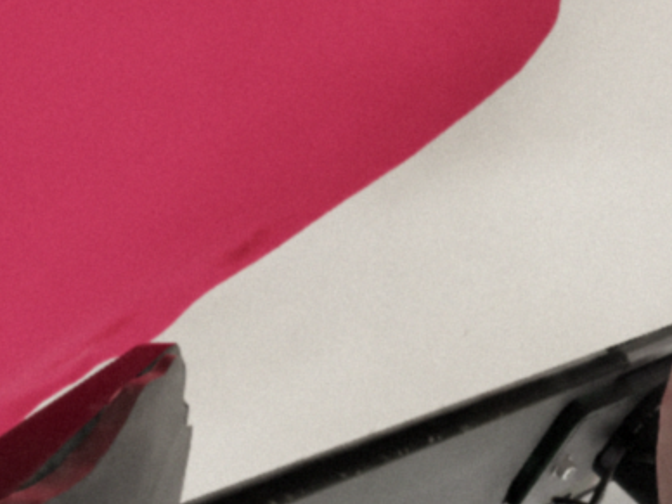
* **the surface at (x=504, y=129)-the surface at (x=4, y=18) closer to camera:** The surface at (x=4, y=18)
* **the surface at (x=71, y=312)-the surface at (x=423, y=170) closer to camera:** The surface at (x=71, y=312)
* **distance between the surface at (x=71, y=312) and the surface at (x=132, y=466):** 13 cm
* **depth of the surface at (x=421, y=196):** 38 cm
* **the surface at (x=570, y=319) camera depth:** 55 cm
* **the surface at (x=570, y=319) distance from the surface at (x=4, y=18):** 39 cm
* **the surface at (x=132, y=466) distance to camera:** 12 cm
